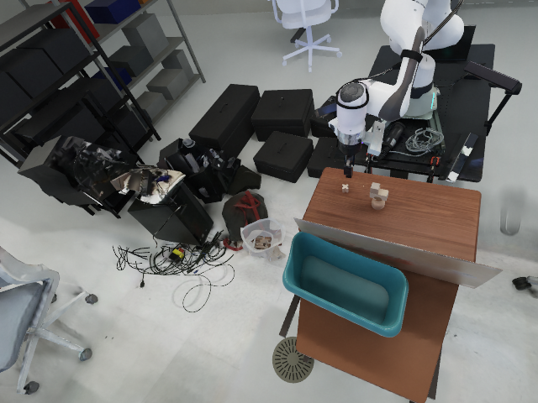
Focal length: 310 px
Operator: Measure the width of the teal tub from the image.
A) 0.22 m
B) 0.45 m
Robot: A
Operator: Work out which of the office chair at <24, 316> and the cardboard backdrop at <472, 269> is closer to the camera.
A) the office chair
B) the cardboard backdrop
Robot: B
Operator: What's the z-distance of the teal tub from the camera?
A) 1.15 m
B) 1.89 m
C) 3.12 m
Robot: A
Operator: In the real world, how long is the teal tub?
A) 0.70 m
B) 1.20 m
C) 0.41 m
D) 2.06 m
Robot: C
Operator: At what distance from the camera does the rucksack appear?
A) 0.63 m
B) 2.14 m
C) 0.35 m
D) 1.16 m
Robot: B
